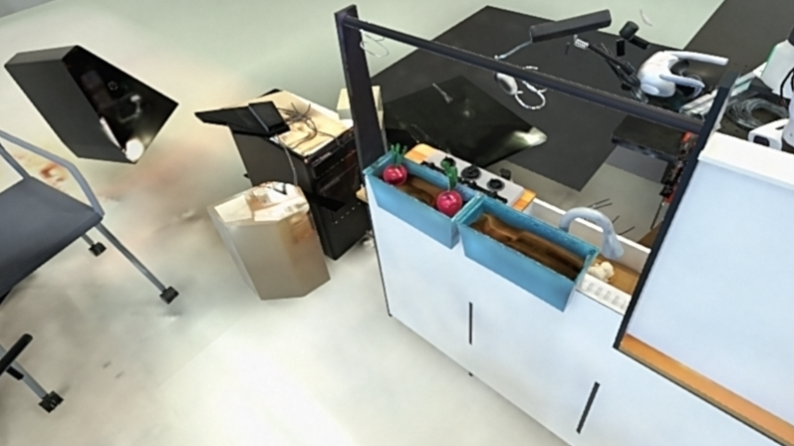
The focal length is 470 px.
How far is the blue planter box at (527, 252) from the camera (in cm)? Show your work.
Real span ≈ 26.7 cm
Edge pixels: (459, 216), (582, 281)
Span in the image = sqrt((582 - 459)^2 + (281 - 216)^2) = 139 px
Depth = focal length * real span / span in the image = 470 * 26.7 / 139 = 90.3 cm
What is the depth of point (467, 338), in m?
1.31
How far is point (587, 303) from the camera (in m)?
0.88
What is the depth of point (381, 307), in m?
1.66
